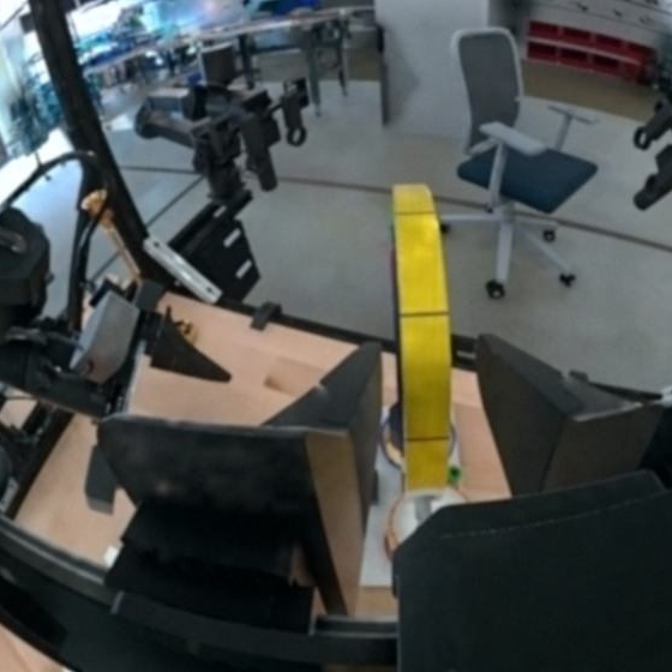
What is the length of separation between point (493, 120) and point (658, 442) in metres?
1.743

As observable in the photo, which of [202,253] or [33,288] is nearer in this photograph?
[33,288]

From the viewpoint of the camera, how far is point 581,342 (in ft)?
4.392

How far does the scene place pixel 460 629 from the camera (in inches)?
0.56

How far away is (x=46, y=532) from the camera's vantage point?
0.352m

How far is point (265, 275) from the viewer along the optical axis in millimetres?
1853

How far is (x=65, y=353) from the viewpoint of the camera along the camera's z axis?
0.704 ft

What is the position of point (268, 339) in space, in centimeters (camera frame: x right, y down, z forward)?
(-9.0, 0.5, 50.1)

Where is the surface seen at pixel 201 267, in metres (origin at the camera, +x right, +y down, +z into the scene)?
(-0.249, -0.120, 0.662)

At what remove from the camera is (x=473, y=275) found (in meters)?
1.660

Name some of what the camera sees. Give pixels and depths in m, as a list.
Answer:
- chair (472, 55): 1.110 m

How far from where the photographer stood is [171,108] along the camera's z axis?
591 mm

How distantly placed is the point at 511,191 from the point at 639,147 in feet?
3.179

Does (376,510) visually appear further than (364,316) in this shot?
No

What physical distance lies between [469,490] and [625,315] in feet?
5.164

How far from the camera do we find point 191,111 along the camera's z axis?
1.736 ft

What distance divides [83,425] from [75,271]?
8.13 inches
